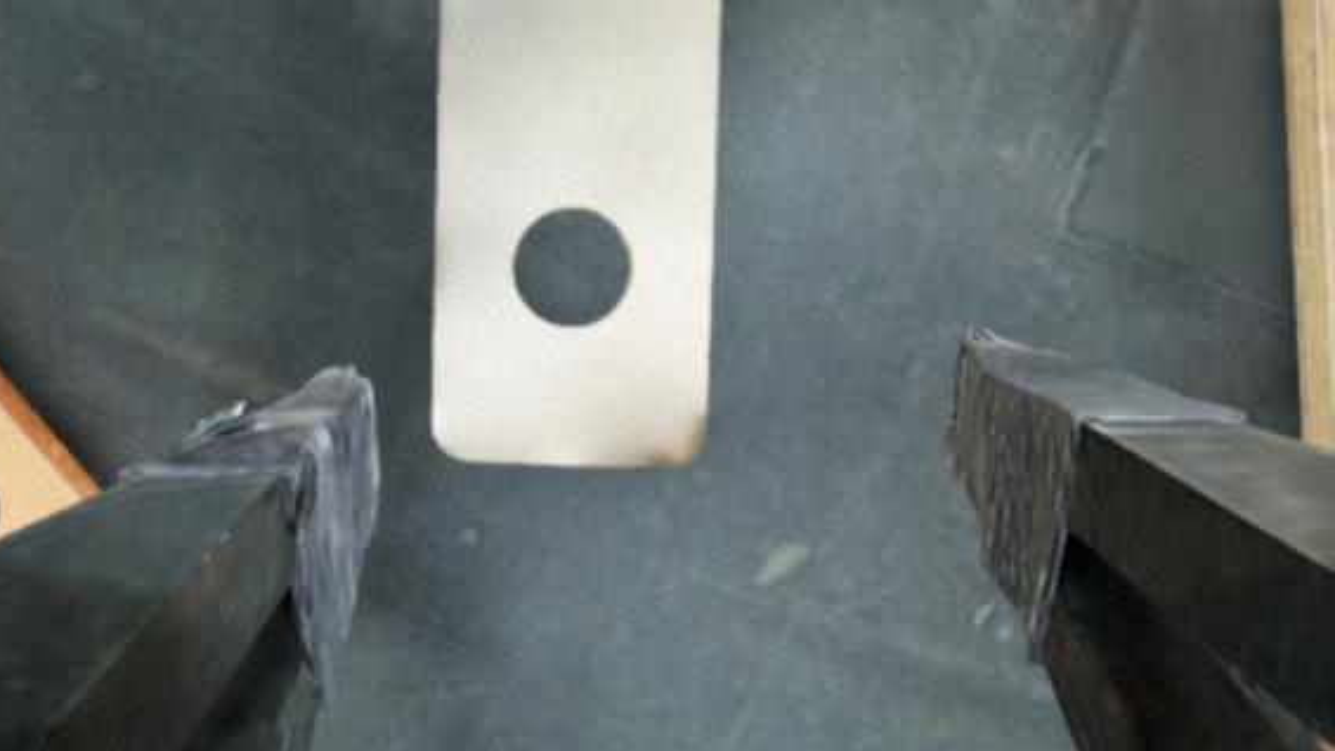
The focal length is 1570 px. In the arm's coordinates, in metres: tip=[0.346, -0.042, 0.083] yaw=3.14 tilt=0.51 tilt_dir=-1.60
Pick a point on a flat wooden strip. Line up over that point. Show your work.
Flat wooden strip: pixel (636, 381)
Spot straight below the gripper: (640, 355)
Offset right in the image ≈ -0.001 m
Offset up in the image ≈ -0.003 m
Image right, in the arm's axes = (cos(yaw), sin(yaw)) = (cos(3.14), sin(3.14)) = (-1.000, 0.002)
Image up, in the arm's axes = (-sin(yaw), cos(yaw)) = (-0.002, -1.000)
Move = offset right × image right + offset up × image up = -0.001 × (-1.000, 0.002) + (-0.003) × (-0.002, -1.000) = (0.001, 0.003) m
New position = tip + move = (0.346, -0.042) + (0.001, 0.003) = (0.347, -0.039) m
Distance to move = √(0.001² + 0.003²) = 0.003 m
Lined up before moving (within 0.02 m)? 0.003 < 0.02, so yes
